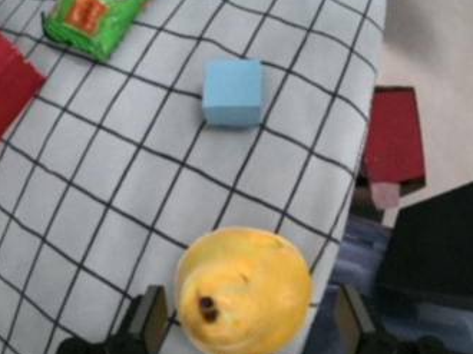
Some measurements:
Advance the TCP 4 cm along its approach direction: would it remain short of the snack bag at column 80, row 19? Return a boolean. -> True
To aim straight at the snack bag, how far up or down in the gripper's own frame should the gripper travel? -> Up 16.0 cm.
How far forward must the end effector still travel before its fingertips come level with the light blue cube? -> Approximately 6.9 cm.
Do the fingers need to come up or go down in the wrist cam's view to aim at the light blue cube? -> Up.
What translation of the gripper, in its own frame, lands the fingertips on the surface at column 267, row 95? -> Right 1.2 cm, then up 9.3 cm, then forward 9.9 cm.
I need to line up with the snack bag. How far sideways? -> Left 13.5 cm.
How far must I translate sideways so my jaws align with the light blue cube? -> Left 1.6 cm.
